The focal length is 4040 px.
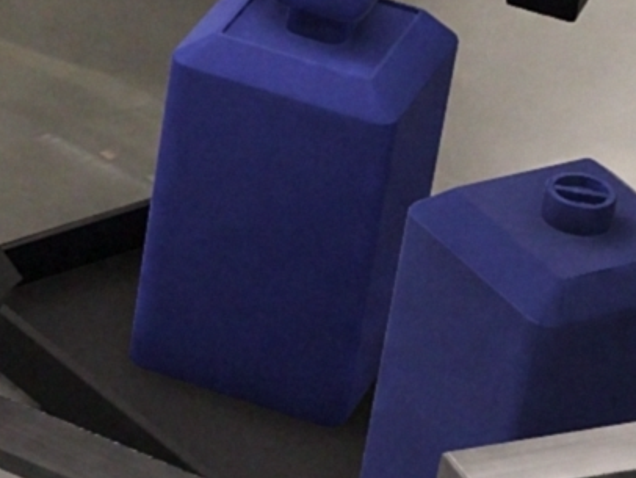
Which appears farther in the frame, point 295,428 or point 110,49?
point 110,49

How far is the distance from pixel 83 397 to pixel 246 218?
4.5 centimetres

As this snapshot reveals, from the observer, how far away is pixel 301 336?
2.501ft

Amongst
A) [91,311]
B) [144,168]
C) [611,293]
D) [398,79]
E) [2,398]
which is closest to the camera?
[2,398]

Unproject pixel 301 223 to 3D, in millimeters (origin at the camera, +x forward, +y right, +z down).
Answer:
(751, -3, -3)

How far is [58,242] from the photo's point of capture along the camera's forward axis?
799 mm

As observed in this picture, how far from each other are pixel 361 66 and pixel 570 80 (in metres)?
0.17

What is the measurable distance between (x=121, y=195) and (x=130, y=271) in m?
0.04

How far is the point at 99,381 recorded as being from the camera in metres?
0.76

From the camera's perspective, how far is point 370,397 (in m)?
0.78

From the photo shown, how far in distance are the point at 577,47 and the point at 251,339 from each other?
184mm

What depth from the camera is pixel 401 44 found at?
2.468 feet

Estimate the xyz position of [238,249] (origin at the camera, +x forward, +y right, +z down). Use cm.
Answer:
(75.8, -1.5, 0.2)

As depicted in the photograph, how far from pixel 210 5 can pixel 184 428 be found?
177mm

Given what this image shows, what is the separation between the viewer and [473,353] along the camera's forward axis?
70.2 centimetres

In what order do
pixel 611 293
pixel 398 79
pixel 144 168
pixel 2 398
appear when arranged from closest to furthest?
1. pixel 2 398
2. pixel 611 293
3. pixel 398 79
4. pixel 144 168

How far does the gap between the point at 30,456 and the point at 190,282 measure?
20.4 cm

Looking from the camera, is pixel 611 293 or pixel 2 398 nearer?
pixel 2 398

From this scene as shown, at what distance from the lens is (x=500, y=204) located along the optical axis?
2.319 ft

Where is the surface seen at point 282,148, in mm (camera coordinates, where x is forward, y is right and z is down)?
(745, -7, -17)

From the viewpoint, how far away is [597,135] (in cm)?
89.1

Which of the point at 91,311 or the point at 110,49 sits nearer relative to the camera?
the point at 91,311

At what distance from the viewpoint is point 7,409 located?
1.878 ft
